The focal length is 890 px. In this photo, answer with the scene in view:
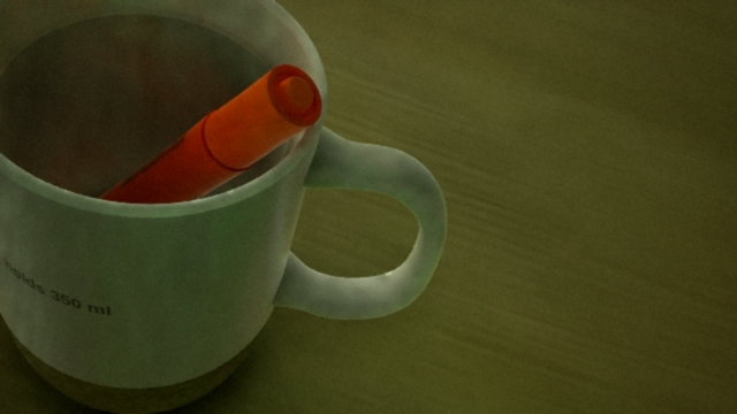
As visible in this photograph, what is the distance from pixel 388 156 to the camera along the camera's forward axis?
227mm

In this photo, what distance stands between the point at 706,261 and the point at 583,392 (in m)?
0.094

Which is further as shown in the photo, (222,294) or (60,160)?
(60,160)

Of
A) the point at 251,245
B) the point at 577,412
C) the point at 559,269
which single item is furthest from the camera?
the point at 559,269

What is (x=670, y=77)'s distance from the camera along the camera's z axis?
17.42 inches

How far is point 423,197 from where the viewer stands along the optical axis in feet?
0.745

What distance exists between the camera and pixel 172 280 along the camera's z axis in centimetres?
20.9

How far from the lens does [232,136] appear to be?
21.1 centimetres

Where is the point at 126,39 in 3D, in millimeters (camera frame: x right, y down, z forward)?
(-69, -47, 251)

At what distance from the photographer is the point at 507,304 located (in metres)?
0.335

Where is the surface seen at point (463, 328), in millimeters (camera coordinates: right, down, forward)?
(35, 44, 324)

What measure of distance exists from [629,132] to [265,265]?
23.7 centimetres

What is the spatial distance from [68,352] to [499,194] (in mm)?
193

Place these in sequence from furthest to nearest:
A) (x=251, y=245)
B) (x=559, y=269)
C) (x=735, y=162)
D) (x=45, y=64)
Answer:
(x=735, y=162) → (x=559, y=269) → (x=45, y=64) → (x=251, y=245)

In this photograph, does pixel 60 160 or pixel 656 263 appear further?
pixel 656 263

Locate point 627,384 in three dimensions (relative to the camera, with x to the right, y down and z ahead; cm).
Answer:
(9.4, 6.5, 32.4)

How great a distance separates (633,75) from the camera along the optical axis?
0.437 meters

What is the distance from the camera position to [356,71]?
0.397 m

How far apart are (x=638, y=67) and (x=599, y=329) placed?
0.164 metres

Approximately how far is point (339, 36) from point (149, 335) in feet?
0.714

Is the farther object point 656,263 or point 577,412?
point 656,263

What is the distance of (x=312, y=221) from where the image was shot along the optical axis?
0.340m

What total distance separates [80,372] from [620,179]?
246mm
